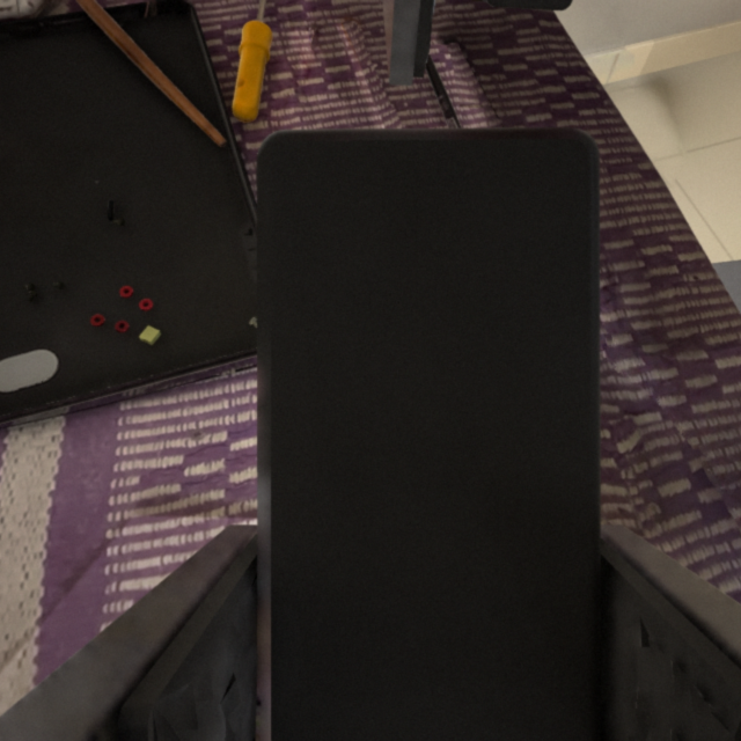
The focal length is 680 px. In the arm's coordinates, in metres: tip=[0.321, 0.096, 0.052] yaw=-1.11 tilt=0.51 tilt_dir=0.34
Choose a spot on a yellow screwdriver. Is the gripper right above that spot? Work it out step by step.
Yellow screwdriver: pixel (254, 39)
Going straight down, the gripper lands at: (388, 668)
Gap right in the picture ≈ -0.062 m
Gap up in the picture ≈ 0.269 m
Picture right, in the arm's axes = (cos(yaw), sin(yaw)) = (cos(-1.11), sin(-1.11)) = (0.445, -0.896)
Picture up, in the arm's axes = (-sin(yaw), cos(yaw)) = (0.896, 0.445)
Move = gap right * picture right + gap up * picture up = -0.062 * (0.445, -0.896) + 0.269 * (0.896, 0.445) = (0.213, 0.175) m
New position = tip + move = (0.321, 0.096) + (0.213, 0.175) = (0.534, 0.271) m
Length of the move = sqrt(0.213^2 + 0.175^2) = 0.276 m
Lined up (within 0.02 m)? 0.276 >= 0.02, so no
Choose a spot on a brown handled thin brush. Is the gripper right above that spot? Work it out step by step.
Brown handled thin brush: pixel (87, 5)
Going straight down, the gripper lands at: (388, 668)
Gap right in the picture ≈ -0.141 m
Gap up in the picture ≈ 0.289 m
Picture right, in the arm's axes = (cos(yaw), sin(yaw)) = (cos(-1.11), sin(-1.11)) = (0.445, -0.896)
Picture up, in the arm's axes = (-sin(yaw), cos(yaw)) = (0.896, 0.445)
Move = gap right * picture right + gap up * picture up = -0.141 * (0.445, -0.896) + 0.289 * (0.896, 0.445) = (0.196, 0.255) m
New position = tip + move = (0.321, 0.096) + (0.196, 0.255) = (0.517, 0.351) m
Length of the move = sqrt(0.196^2 + 0.255^2) = 0.322 m
Lined up (within 0.02 m)? 0.322 >= 0.02, so no
